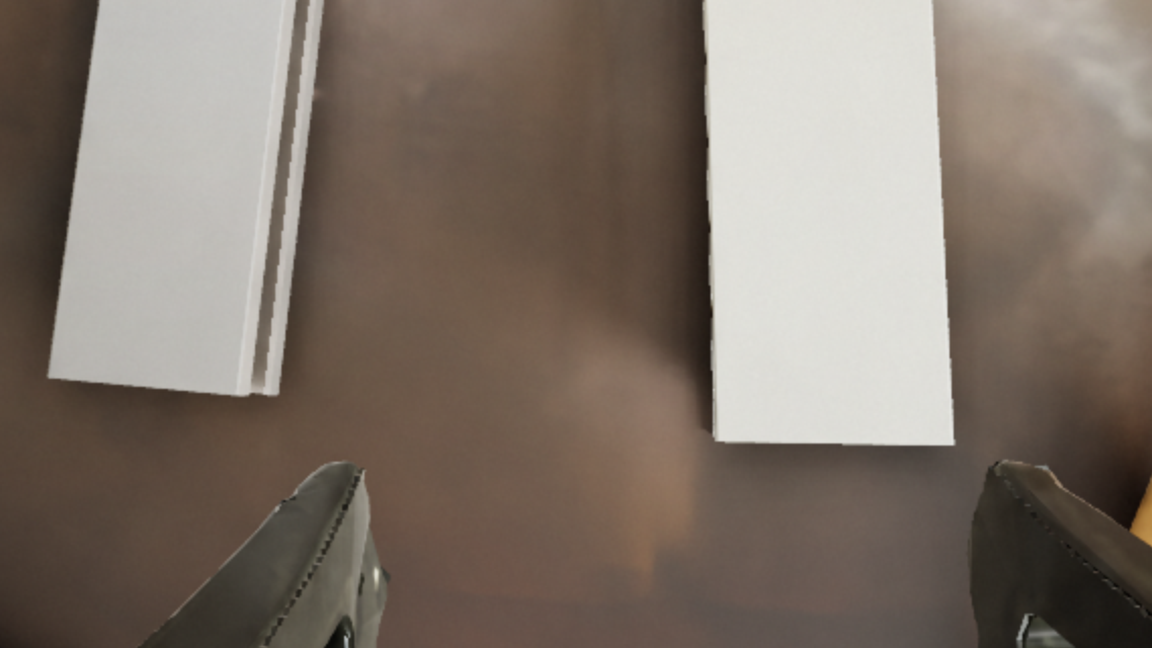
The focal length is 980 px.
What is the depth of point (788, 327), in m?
0.176
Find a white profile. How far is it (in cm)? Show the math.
Position in the image: (193, 274)
Edges: (85, 99), (309, 125)
Span in pixels = √((309 - 85)² + (125 - 99)²) = 226 px
True span ≈ 4.5 cm
Depth = focal length × true span / span in pixels = 980 × 4.5 / 226 = 19.5 cm
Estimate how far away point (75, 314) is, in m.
0.195
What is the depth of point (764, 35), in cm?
18.2
